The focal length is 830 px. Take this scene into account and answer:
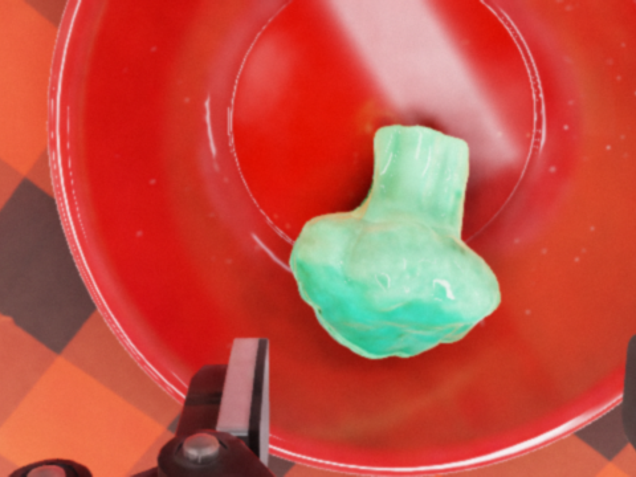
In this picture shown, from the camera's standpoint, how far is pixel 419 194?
0.217 meters

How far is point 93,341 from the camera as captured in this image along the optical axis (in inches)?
10.20

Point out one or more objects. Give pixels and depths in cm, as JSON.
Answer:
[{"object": "broccoli", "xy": [422, 297], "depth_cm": 20.3}]

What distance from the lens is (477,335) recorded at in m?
0.239

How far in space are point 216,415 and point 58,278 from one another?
5.36 inches

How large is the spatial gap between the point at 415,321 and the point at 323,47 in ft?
0.268

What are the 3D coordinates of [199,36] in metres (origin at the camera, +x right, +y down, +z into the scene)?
(-0.032, -0.054, 0.223)

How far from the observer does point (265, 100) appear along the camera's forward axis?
0.778ft

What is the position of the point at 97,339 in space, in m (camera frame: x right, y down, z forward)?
(-0.069, 0.032, 0.259)

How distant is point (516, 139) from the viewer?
242mm

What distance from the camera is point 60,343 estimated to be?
0.259 meters

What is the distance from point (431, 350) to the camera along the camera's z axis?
24.0 centimetres

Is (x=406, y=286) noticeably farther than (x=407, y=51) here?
No

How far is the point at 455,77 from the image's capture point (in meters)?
0.236

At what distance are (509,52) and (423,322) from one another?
0.083 metres

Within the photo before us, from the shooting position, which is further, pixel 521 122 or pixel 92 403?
pixel 92 403

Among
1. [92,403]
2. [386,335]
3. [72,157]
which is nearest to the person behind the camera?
[72,157]

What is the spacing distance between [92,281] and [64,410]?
8.9 centimetres
